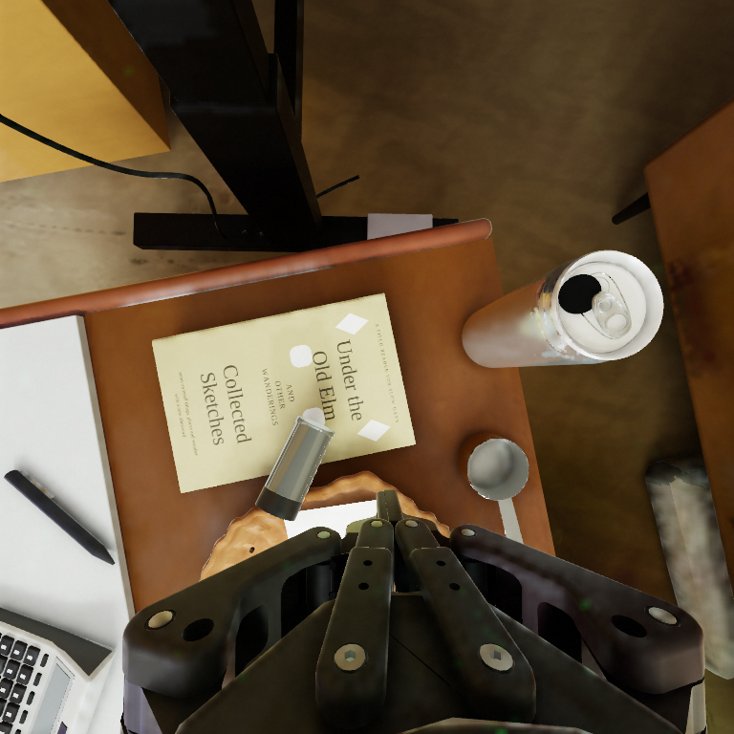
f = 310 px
Q1. Tell me which of the silver can near (533, 315) and the pale yellow book near (287, 369) is more distant from the lens. Reply in plain English.
A1. My answer is the pale yellow book.

Q2. Tell me which of the spot at (637, 541) and the spot at (170, 42) is more distant from the lens. Reply in plain English.
A2. My answer is the spot at (637, 541).

Q3. Tell me which of the spot at (347, 193) and the pen near (41, 498) is more distant from the lens. Reply in plain English.
A3. My answer is the spot at (347, 193).

Q4. Tell me which of the spot at (346, 257) and the spot at (574, 181) is more distant from the lens. Reply in plain English.
A4. My answer is the spot at (574, 181).

Q5. Find the depth of the spot at (46, 63). In cm, please. No need to be exact. Reply in plain English.
A5. Roughly 53 centimeters from the viewpoint.

Q6. How far is the pale yellow book near (287, 369) located from the silver can near (533, 315) (cm)? No need to be exact. Reply in plain English.
A6. My estimate is 19 centimeters.

Q7. So how far away from us is the spot at (711, 161) in this picture (cm)? No need to be exact. Reply in plain English.
A7. Its depth is about 51 centimeters.

